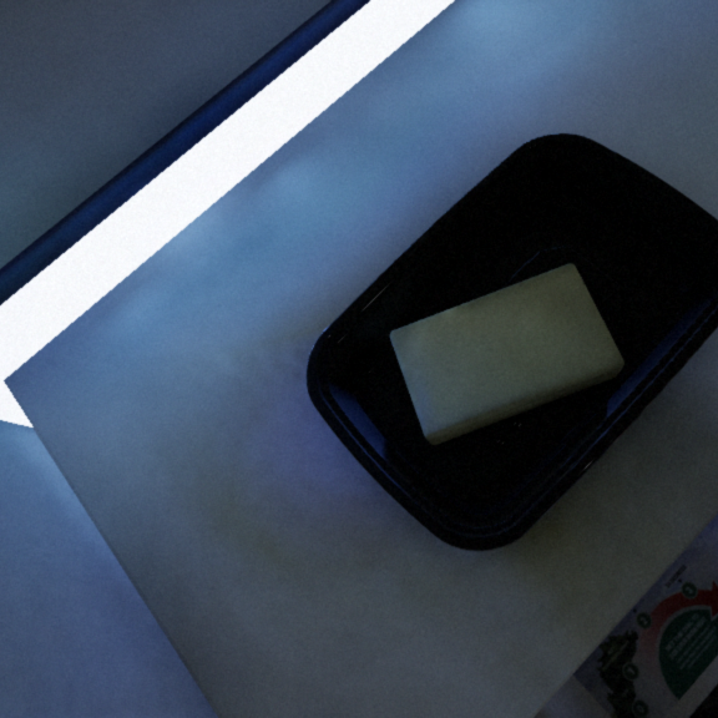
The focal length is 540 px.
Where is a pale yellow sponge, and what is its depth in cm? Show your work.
Location: (509, 362)
Endpoints: (407, 389), (601, 316)
Size in pixels = sqrt((601 - 407)^2 + (389 - 316)^2) = 207 px
Actual size: about 11.3 cm
Distance from the camera = focal length * actual size / size in pixels = 540 * 11.3 / 207 = 29.5 cm
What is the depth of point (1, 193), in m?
0.301
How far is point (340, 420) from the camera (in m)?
0.280
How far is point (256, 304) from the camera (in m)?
0.356
